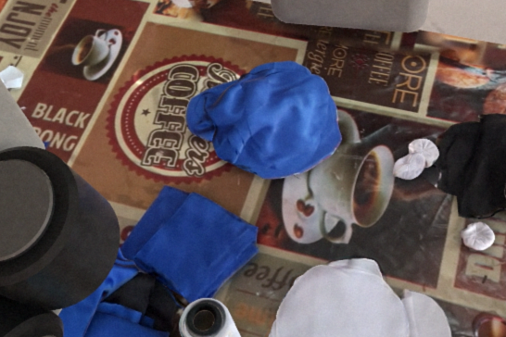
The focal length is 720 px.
- How wide should I open the fingers to get around the blue cloth at pixel (276, 116)?
A: 3.2 cm
B: 13.4 cm
C: 6.6 cm
- B
- Could a parallel gripper set to 5 cm close around the blue fabric square at pixel (184, 259)?
A: No
B: Yes
- A
- Please compare the white thread spool and the white rounded sheet at pixel (424, 318) and say which is nearer to the camera.
A: the white thread spool
B: the white rounded sheet
- A
- Compare the black cloth at pixel (142, 296) with the blue cloth at pixel (276, 116): which one is closer to the camera?
A: the black cloth
B: the blue cloth
- A
